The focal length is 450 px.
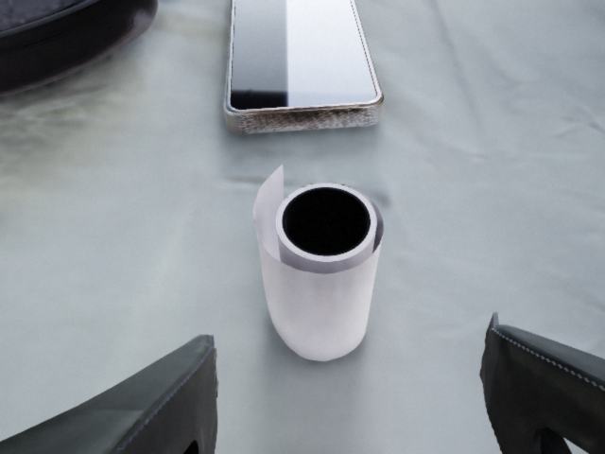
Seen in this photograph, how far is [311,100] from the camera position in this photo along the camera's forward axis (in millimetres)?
226

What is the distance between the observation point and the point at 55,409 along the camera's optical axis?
15.0 centimetres

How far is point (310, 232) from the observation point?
145 mm

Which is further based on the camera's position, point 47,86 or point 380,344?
point 47,86

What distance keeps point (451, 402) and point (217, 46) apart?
0.797 ft

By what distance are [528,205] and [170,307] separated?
15.7cm

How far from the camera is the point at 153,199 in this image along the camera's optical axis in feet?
0.677

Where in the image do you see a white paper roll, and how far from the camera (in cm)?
[342, 228], 14.2 cm

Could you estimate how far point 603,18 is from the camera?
294mm

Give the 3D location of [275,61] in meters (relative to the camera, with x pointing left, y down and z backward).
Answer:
(0.015, -0.091, -0.248)

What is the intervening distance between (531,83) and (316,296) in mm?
207

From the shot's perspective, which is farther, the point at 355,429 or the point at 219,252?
the point at 219,252

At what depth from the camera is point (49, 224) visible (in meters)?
0.198

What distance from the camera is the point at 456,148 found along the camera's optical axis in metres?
0.220

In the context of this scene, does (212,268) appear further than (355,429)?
Yes

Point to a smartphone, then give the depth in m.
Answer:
(275, 45), 0.258 m

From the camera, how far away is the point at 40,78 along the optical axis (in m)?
0.245

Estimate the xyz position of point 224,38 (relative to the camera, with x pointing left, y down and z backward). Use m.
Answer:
(0.051, -0.122, -0.291)

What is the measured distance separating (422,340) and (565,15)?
0.261 metres
